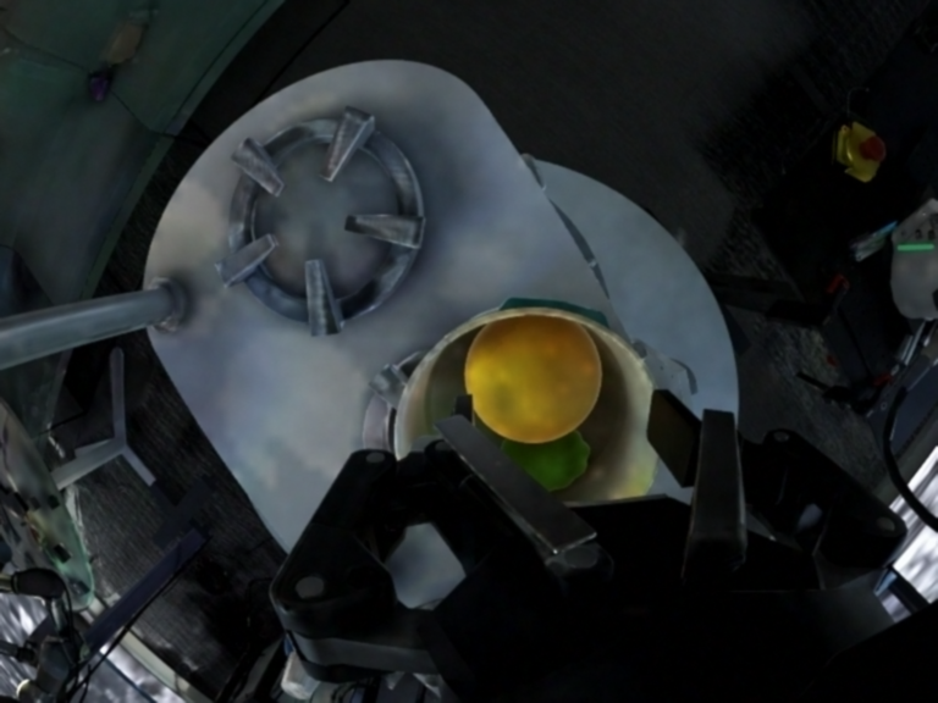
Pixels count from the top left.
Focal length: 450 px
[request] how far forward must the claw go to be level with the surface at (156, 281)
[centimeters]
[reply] 11.2 centimeters
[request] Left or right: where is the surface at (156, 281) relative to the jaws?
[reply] left
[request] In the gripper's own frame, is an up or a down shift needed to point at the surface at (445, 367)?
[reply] down
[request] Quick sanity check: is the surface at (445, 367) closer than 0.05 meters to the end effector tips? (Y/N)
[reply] N
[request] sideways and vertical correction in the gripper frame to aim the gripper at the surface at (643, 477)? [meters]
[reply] right by 0.047 meters and down by 0.045 meters
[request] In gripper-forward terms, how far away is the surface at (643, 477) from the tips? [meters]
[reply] 0.014 meters
